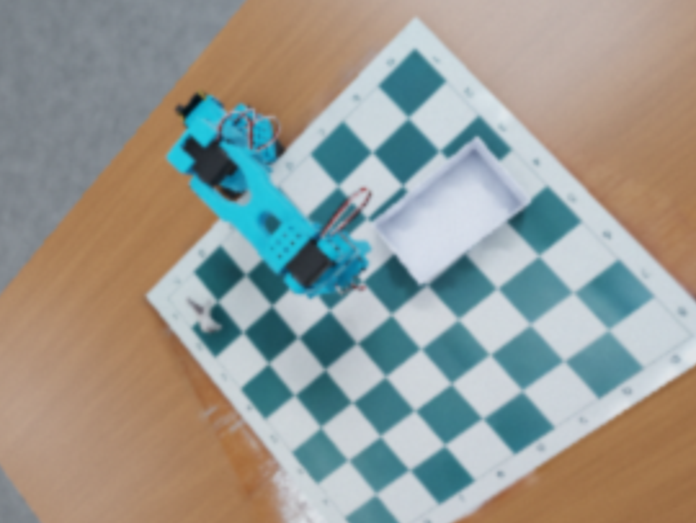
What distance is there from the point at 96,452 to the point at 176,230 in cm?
37.8

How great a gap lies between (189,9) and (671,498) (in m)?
1.552

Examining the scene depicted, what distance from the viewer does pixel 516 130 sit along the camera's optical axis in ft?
2.377

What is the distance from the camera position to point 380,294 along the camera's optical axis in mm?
738

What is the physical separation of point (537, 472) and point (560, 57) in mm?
483

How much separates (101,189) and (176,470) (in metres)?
0.442

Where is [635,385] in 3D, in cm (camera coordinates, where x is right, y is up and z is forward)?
(31.2, -15.2, 69.2)

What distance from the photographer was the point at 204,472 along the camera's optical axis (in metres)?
0.767

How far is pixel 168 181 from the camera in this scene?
0.792m

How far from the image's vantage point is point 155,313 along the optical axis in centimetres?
78.8

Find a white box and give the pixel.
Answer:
[454, 197]

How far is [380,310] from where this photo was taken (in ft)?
2.420

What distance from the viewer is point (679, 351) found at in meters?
0.688

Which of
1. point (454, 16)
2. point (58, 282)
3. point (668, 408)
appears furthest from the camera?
point (58, 282)

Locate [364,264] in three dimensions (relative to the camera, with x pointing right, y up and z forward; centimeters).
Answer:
(0.6, -0.9, 59.2)

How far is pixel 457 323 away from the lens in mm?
723

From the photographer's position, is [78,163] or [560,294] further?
[78,163]

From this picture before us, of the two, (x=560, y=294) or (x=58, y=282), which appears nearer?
(x=560, y=294)
